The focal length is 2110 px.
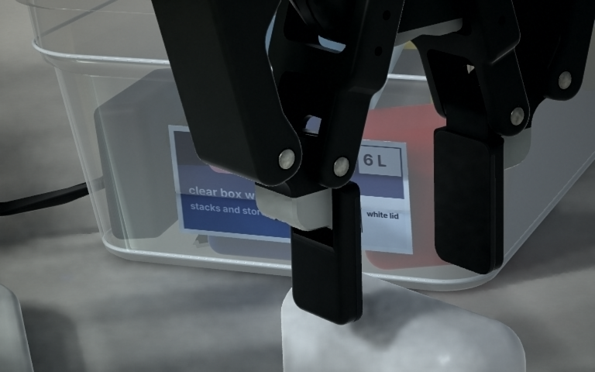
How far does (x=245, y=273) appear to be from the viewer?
29.23 inches

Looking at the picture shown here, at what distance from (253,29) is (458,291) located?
0.246 m

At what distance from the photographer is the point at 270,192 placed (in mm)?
527

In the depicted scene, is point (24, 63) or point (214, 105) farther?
point (24, 63)

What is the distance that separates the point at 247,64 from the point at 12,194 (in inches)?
14.29

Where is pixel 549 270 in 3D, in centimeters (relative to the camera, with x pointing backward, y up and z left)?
(-73.4, -3.0, -8.8)

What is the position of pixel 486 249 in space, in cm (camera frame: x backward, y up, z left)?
(-56.9, -1.7, -5.1)

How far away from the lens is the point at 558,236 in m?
0.769

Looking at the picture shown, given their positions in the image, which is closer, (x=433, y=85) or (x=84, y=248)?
(x=433, y=85)

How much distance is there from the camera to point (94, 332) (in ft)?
2.274

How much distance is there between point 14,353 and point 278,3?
19.0 cm

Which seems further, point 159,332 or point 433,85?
point 159,332

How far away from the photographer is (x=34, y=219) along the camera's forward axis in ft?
2.656

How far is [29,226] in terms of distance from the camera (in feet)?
2.630

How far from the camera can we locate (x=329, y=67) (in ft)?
1.705

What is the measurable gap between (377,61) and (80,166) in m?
0.376

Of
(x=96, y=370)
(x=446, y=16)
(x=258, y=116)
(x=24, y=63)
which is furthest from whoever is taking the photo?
(x=24, y=63)

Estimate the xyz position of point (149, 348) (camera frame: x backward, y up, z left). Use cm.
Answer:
(-67.8, -5.2, 4.8)

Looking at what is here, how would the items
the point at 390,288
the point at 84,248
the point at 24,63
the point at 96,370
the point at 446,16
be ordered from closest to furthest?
the point at 446,16 → the point at 390,288 → the point at 96,370 → the point at 84,248 → the point at 24,63

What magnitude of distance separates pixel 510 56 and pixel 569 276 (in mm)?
192

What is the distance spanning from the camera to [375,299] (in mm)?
564

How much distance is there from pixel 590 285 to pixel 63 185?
237 mm

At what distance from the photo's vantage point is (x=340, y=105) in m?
0.517
